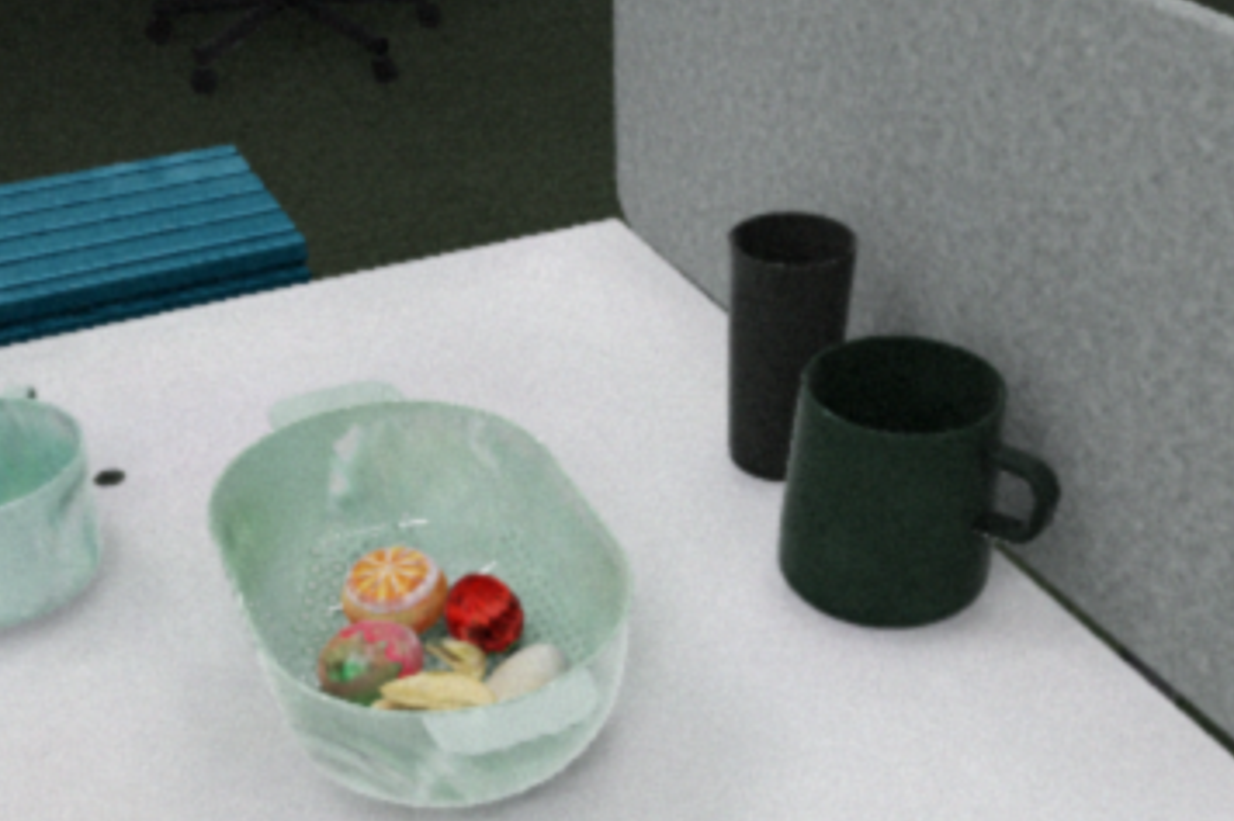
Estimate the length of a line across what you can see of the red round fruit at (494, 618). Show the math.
True span: about 4.4 cm
Edge pixels: (447, 592), (521, 633)
Apparent span = sqrt((521 - 447)^2 + (633 - 592)^2) = 85 px
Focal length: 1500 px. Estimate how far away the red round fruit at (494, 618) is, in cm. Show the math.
Depth = focal length * true span / apparent span = 1500 * 4.4 / 85 = 77.6 cm
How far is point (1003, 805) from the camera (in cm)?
72.1
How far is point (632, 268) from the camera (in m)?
1.17
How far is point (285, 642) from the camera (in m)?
0.79
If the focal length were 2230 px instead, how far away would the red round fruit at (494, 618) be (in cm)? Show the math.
Depth = focal length * true span / apparent span = 2230 * 4.4 / 85 = 115.4 cm
